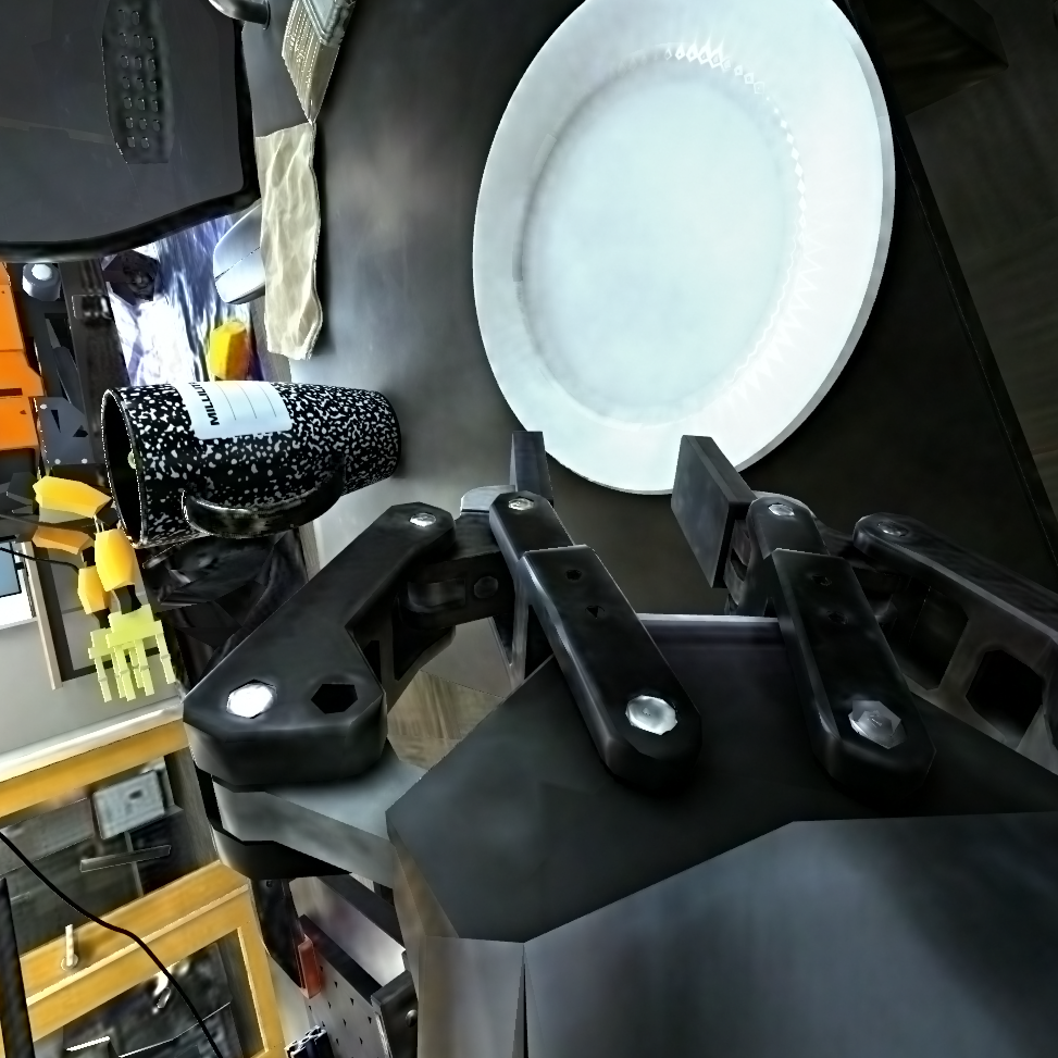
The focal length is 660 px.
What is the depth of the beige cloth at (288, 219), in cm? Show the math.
Physical span ≈ 16.5 cm
Edge pixels: (285, 128), (295, 359)
Span in the image = √((295 - 285)² + (359 - 128)²) = 231 px
Depth = focal length · physical span / span in the image = 660 · 16.5 / 231 = 47.1 cm
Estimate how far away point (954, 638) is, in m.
0.117
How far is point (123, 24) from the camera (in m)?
0.929
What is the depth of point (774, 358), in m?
0.219
